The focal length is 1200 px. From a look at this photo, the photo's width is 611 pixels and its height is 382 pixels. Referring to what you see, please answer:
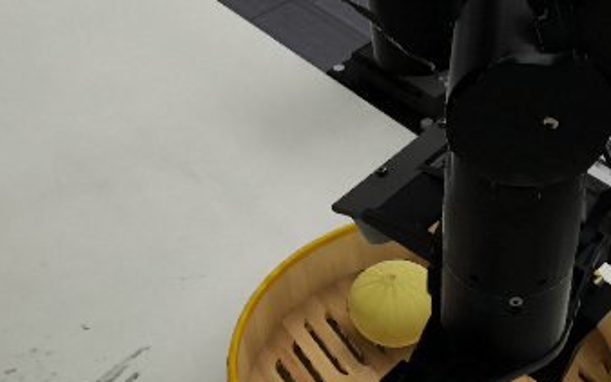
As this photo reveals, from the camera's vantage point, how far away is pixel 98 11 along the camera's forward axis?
1.065m

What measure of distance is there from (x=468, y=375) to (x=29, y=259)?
15.75 inches

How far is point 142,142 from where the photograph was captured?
91.3 cm

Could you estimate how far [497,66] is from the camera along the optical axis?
1.325ft

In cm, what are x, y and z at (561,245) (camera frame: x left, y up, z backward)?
(-10.2, -2.2, -47.5)

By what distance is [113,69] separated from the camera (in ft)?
3.257

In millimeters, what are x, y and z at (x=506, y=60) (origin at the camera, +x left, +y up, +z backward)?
(-68, 44, -404)

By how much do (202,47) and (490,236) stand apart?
1.876ft

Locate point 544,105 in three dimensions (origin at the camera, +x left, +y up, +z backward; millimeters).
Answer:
(-82, 29, -409)

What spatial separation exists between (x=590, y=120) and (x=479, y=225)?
7.4 cm

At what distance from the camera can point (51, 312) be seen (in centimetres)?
78.6

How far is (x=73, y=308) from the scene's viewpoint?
0.786 metres

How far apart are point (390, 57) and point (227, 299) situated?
0.240 m

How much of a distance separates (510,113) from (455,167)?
0.166ft

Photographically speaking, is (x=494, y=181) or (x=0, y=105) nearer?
(x=494, y=181)

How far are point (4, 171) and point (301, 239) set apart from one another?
0.246 metres

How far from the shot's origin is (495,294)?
1.609 feet

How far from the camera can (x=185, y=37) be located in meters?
1.016

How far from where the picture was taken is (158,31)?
102.8cm
